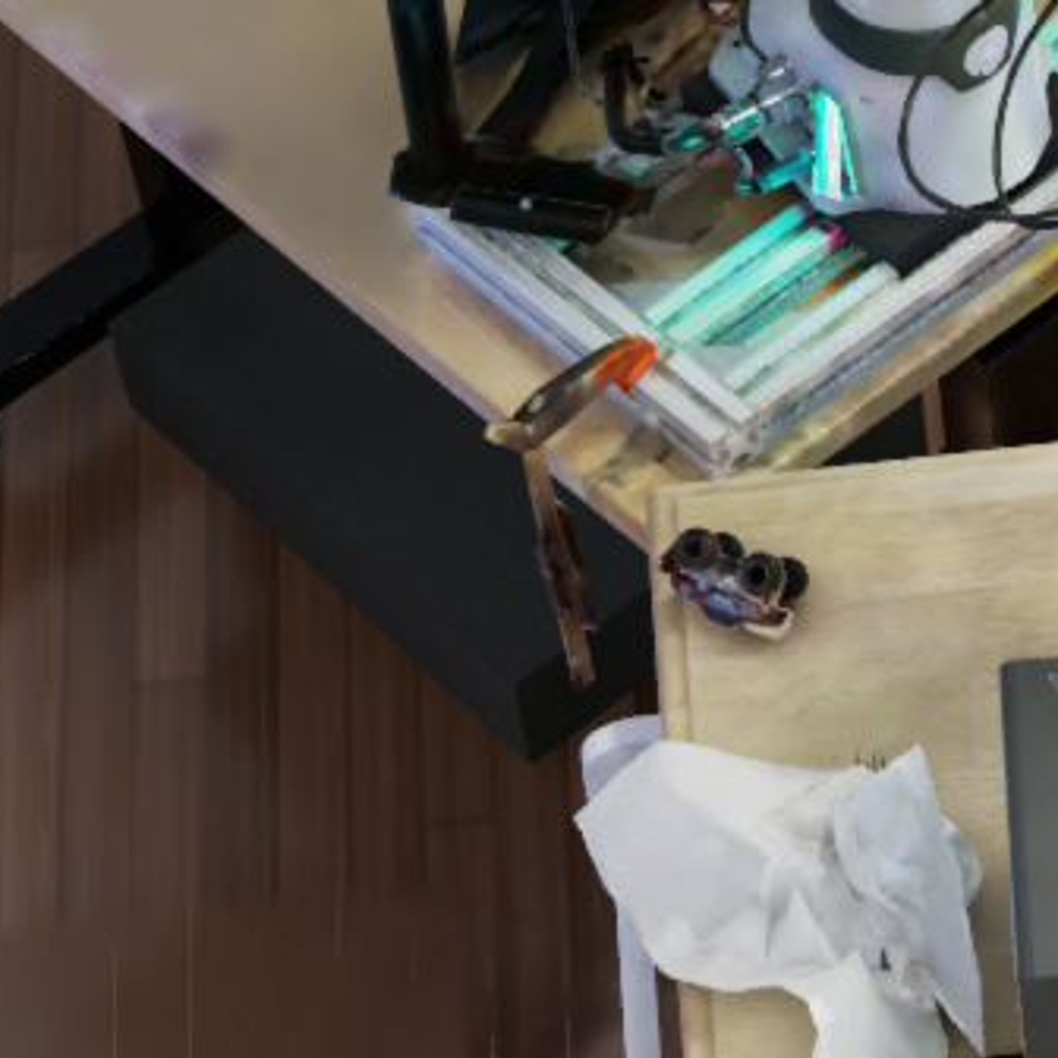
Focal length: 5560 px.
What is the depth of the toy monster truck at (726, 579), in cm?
318.3
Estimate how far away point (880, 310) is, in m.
3.36
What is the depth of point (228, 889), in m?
4.26
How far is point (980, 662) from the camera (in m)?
3.18
